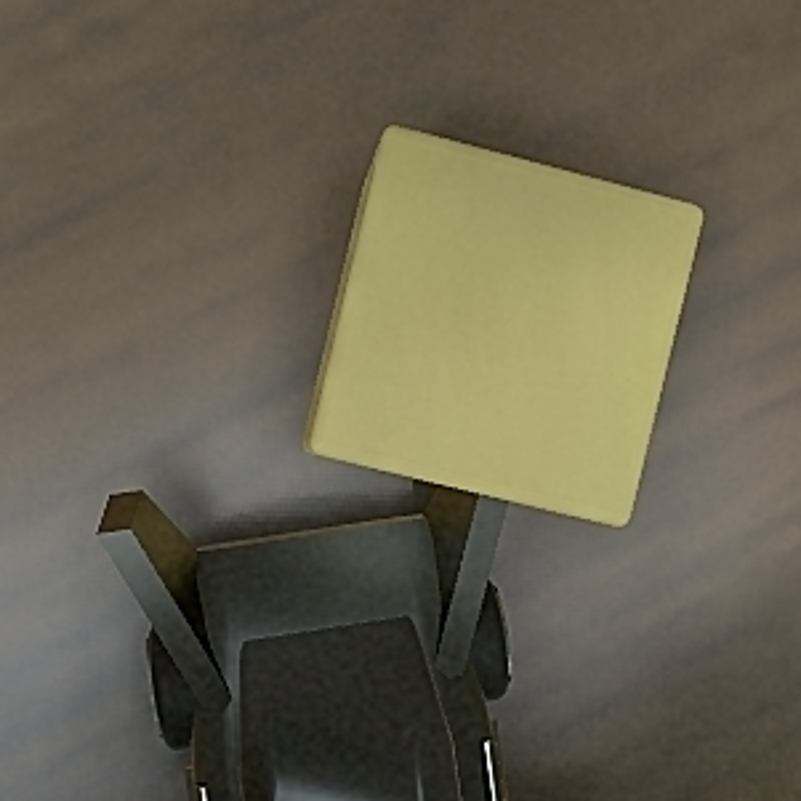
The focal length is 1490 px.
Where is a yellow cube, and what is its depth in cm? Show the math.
Pixel: (480, 349)
Opposite edges: (338, 285), (667, 366)
Size in pixels = √((667 − 338)² + (366 − 285)²) = 339 px
Physical size ≈ 2.6 cm
Distance from the camera = focal length × physical size ÷ size in pixels = 1490 × 2.6 ÷ 339 = 11.4 cm
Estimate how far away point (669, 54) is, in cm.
14.1
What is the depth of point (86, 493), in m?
0.14
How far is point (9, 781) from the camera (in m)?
0.14
